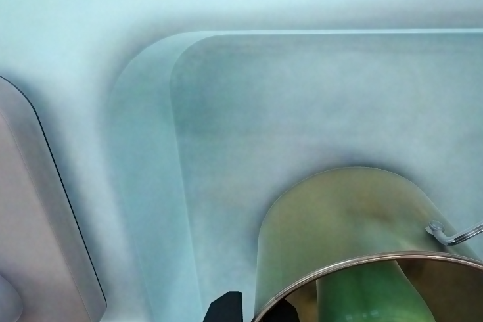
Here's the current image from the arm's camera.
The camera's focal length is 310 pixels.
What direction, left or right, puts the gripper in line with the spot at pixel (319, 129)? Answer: Right, no doubt.
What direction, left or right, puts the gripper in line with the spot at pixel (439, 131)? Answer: Right, no doubt.
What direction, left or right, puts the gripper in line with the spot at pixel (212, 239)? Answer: Left, no doubt.
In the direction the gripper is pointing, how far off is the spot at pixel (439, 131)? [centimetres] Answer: Approx. 4.5 cm.
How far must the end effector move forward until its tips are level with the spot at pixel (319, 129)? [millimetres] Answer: 46 mm ahead.
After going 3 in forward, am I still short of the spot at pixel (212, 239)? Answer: no
